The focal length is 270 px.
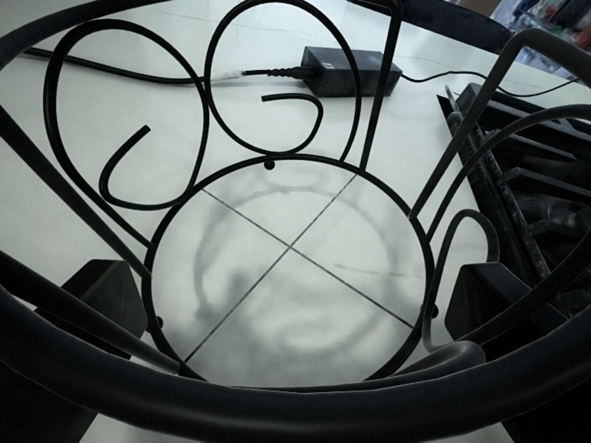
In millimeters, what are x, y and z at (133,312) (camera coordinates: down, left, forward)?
(22, 38, 65)

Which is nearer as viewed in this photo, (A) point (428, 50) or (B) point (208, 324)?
(B) point (208, 324)

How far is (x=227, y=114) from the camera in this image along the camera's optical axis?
0.786 ft

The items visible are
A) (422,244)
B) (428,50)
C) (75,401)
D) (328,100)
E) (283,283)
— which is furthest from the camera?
(428,50)

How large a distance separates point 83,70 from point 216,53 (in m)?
0.130

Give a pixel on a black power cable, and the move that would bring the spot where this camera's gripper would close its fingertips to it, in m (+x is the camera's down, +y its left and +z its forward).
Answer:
(145, 77), offset (-0.137, 0.130, 0.159)

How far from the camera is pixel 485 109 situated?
31.1cm

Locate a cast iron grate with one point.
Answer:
[505,182]

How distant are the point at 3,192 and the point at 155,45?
211mm

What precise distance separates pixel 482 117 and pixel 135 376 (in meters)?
0.399

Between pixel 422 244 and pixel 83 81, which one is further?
pixel 83 81

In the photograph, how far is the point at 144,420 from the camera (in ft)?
0.059

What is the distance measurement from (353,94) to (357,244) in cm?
20.4

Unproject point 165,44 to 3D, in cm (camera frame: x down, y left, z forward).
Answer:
(-5.9, 4.4, 9.1)

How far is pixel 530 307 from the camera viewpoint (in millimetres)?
41

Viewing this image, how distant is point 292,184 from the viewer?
0.207 meters

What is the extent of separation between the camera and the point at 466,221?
23.0cm

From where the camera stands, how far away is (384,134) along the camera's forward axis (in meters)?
0.284

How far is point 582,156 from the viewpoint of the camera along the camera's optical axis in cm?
33.5
